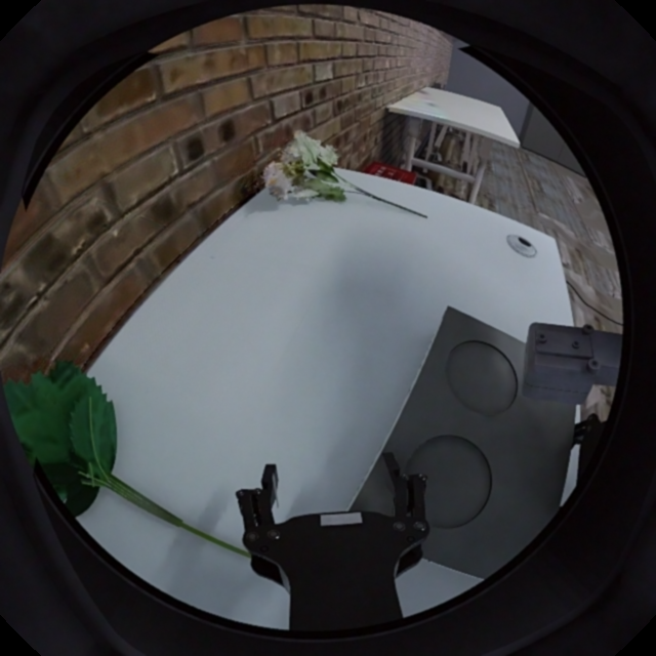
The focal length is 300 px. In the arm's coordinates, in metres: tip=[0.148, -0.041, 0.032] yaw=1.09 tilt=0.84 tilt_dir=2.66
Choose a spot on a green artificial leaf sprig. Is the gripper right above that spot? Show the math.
Green artificial leaf sprig: at (74, 431)
Going straight down, the gripper lands at: (328, 480)
Offset right in the picture ≈ -0.232 m
Offset up in the picture ≈ 0.018 m
Picture right, in the arm's axes = (cos(yaw), sin(yaw)) = (cos(1.09), sin(1.09)) = (0.462, 0.887)
Picture up, in the arm's axes = (-sin(yaw), cos(yaw)) = (-0.887, 0.462)
Move = offset right × picture right + offset up × picture up = -0.232 × (0.462, 0.887) + 0.018 × (-0.887, 0.462) = (-0.123, -0.197) m
Goal = tip + move = (0.148, -0.041) + (-0.123, -0.197) = (0.025, -0.238) m
Length of the move = √((-0.123)² + (-0.197)²) = 0.232 m
Lined up (within 0.02 m)? 0.232 ≥ 0.02, so no
